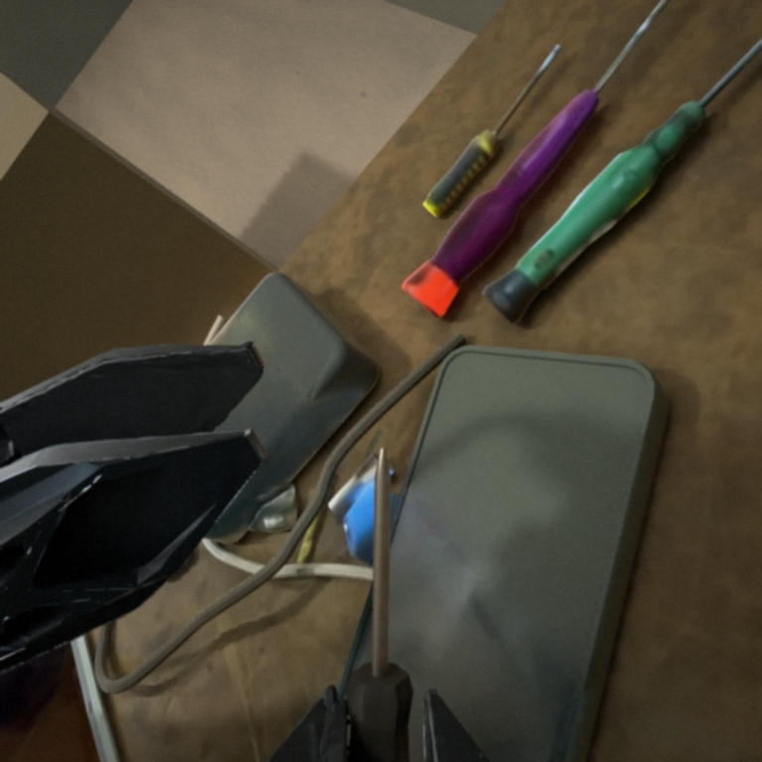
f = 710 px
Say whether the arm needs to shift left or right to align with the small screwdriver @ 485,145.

right

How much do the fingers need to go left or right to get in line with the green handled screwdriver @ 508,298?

45 millimetres to the right

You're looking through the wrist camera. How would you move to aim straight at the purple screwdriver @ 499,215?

45 millimetres to the right, 52 millimetres up

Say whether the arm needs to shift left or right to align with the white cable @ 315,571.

left

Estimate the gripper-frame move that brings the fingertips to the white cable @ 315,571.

25 millimetres to the left, 69 millimetres down, 122 millimetres forward

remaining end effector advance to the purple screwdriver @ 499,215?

roughly 178 millimetres

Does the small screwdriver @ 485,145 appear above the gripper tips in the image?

yes

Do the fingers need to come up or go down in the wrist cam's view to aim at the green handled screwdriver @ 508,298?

up

